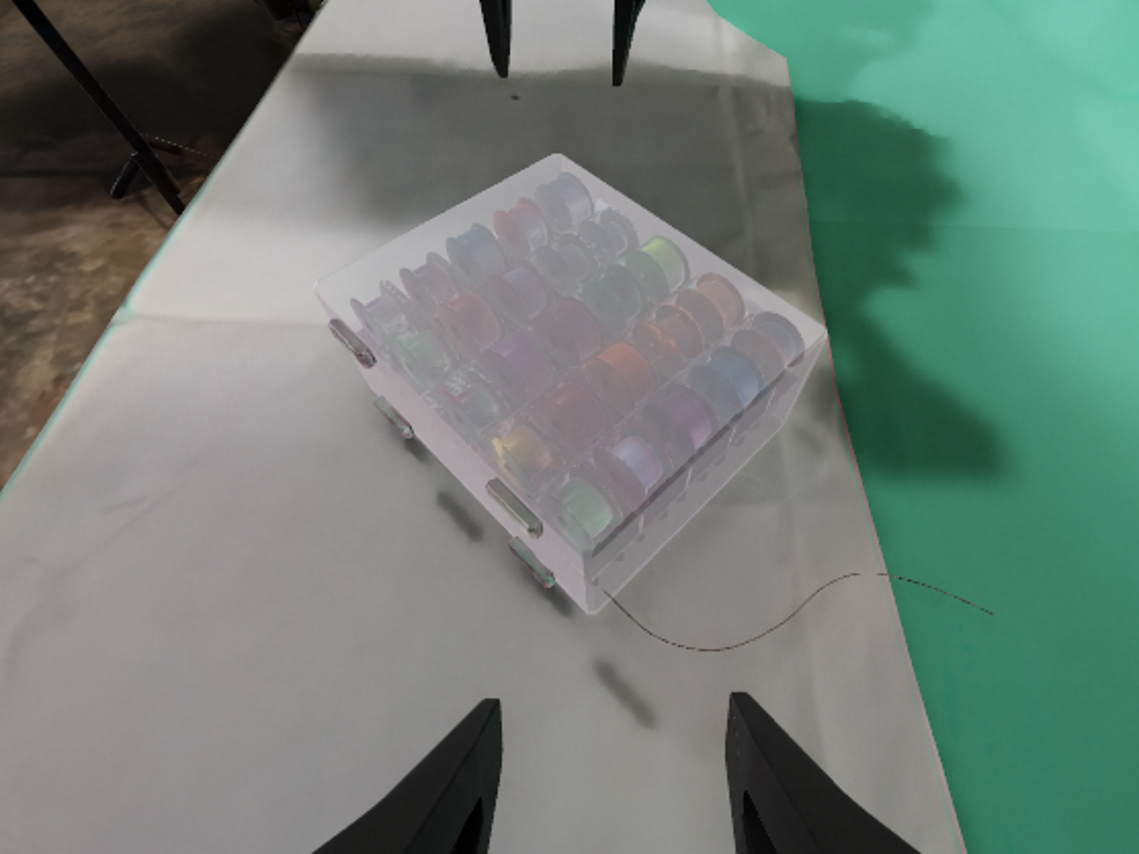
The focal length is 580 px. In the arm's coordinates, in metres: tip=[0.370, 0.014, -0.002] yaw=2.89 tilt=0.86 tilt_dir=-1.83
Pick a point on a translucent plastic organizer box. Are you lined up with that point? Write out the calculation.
Translucent plastic organizer box: at (629, 324)
Where the gripper would land if lowered straight down: (610, 747)
Error right in the image: about 0.002 m
Error up in the image: about 0.103 m
Image right, in the arm's axes = (cos(yaw), sin(yaw)) = (cos(2.89), sin(2.89)) = (-0.969, 0.249)
Image up, in the arm's axes = (-sin(yaw), cos(yaw)) = (-0.249, -0.969)
Move = error right * image right + error up * image up = 0.002 * (-0.969, 0.249) + 0.103 * (-0.249, -0.969) = (-0.028, -0.099) m
Target = tip + move = (0.370, 0.014) + (-0.028, -0.099) = (0.342, -0.085) m
Distance to move = sqrt((-0.028)^2 + (-0.099)^2) = 0.103 m
Lined up (within 0.02 m)? 0.103 >= 0.02, so no
